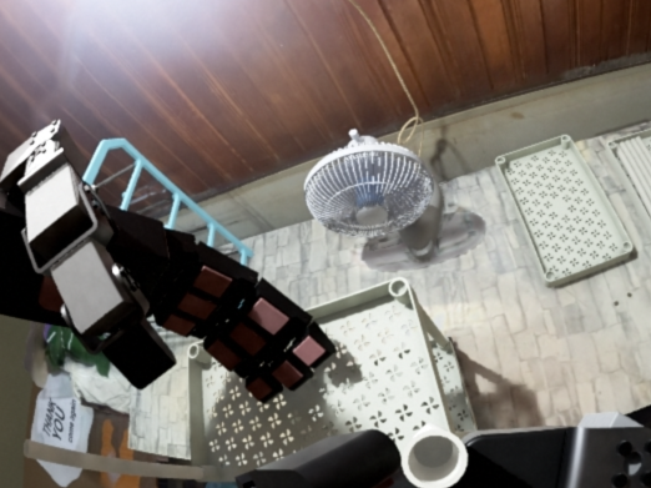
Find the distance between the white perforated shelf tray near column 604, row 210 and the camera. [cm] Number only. 50
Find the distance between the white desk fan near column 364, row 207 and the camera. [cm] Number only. 51
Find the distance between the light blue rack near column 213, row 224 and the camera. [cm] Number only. 71
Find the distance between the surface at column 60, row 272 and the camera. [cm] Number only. 14
